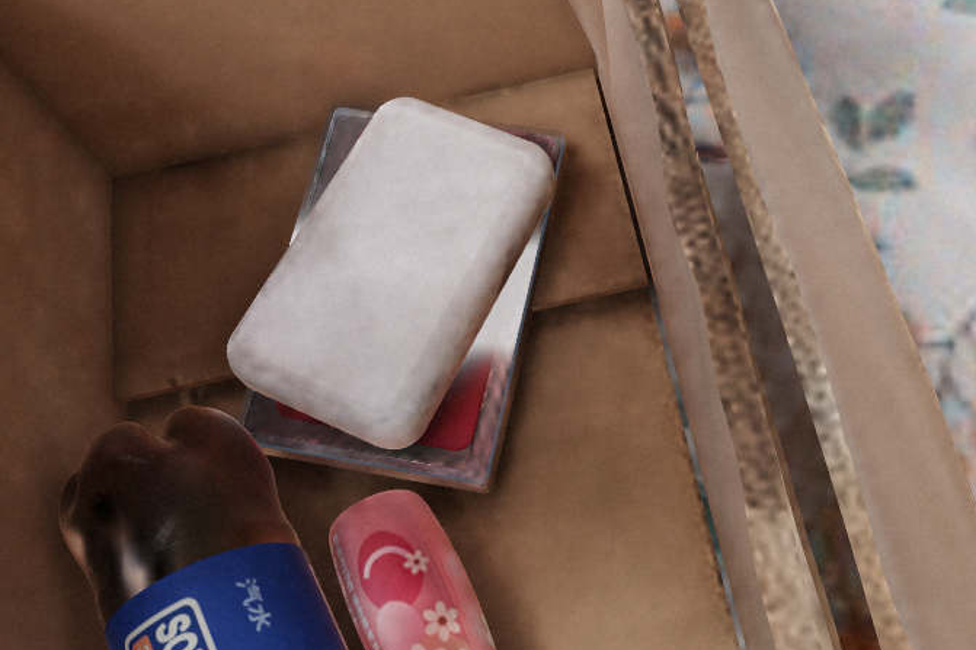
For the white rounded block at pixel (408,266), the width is 66 mm.
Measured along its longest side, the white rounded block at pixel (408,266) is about 107 mm.
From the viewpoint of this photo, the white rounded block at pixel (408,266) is 320 mm away.
